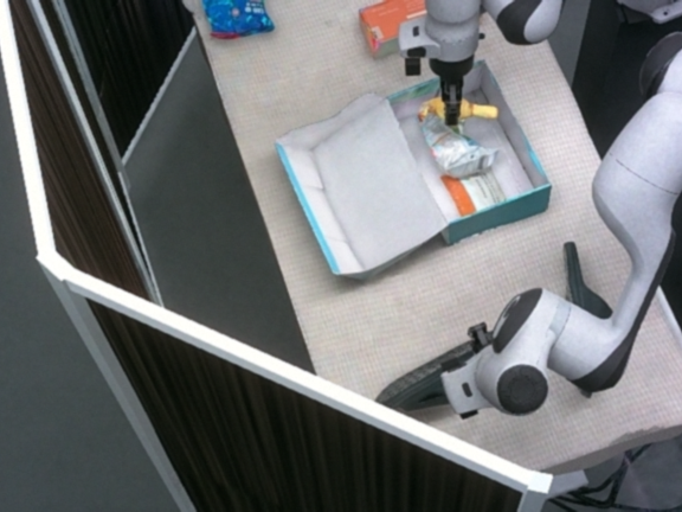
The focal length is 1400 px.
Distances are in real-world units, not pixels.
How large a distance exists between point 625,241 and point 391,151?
686 millimetres

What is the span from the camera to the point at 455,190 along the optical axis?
2.52 meters

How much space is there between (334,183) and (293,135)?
0.374 ft

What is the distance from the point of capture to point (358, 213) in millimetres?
2499

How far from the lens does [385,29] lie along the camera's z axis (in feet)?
8.60

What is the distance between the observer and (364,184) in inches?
98.51

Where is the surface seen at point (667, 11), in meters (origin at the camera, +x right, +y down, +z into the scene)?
(0.616, -0.462, 2.662)

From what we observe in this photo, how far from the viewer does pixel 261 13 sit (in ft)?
8.78

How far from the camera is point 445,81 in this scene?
232.8cm

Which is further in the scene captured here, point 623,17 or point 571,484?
point 571,484

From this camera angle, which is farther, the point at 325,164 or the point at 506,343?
the point at 325,164

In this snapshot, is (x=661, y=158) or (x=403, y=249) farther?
(x=403, y=249)

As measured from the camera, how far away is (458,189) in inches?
99.30

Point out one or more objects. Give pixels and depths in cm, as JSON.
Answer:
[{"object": "yellow rubber chicken", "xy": [490, 114], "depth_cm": 241.7}]

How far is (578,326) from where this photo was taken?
1.93m

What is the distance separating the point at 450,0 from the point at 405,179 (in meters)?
0.39

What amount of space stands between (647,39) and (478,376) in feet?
3.40

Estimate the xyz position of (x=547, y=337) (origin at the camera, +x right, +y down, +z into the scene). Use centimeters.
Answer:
(28.1, 11.0, 191.6)
